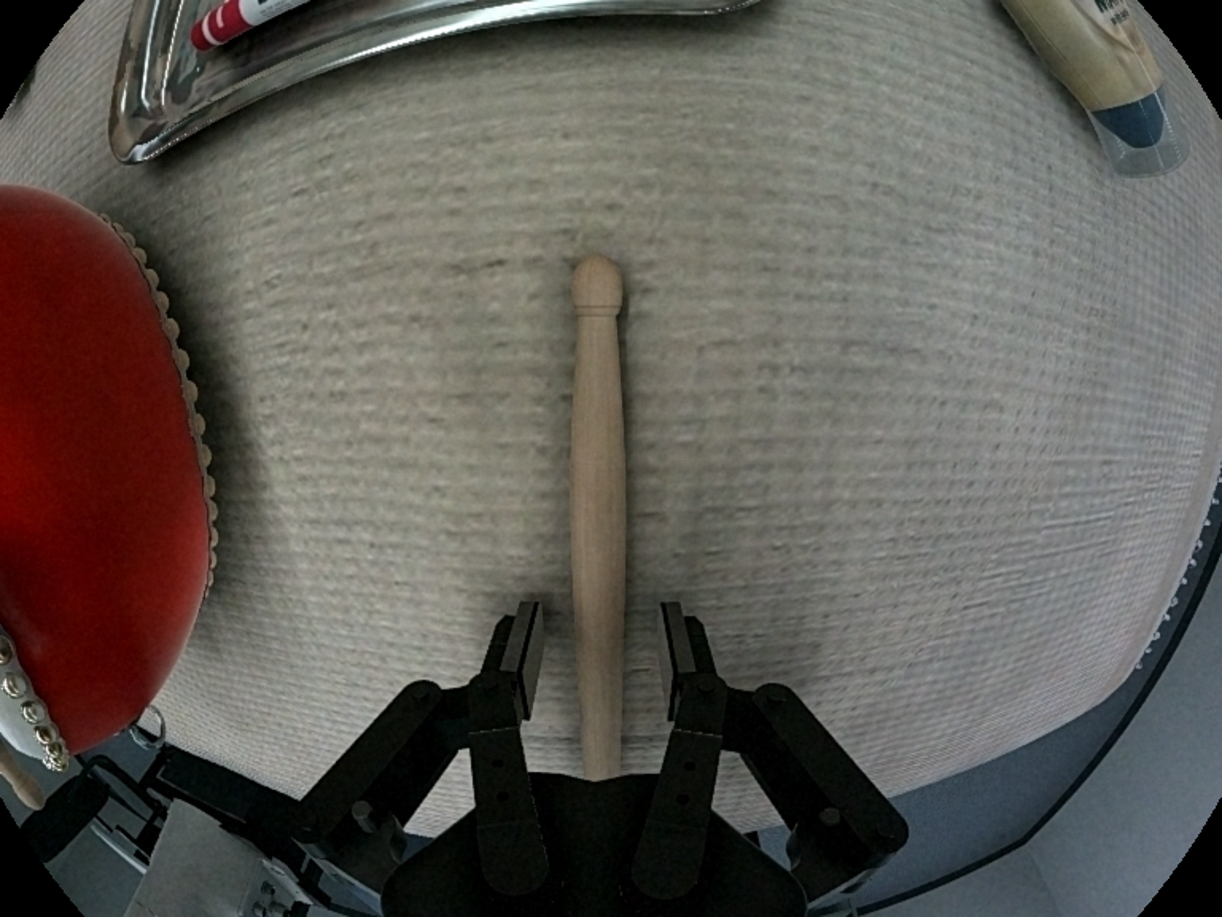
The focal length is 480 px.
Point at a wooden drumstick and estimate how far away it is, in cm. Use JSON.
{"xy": [591, 497], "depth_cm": 13.4}
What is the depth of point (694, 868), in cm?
6.2
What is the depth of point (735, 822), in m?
0.222
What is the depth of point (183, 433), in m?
0.120
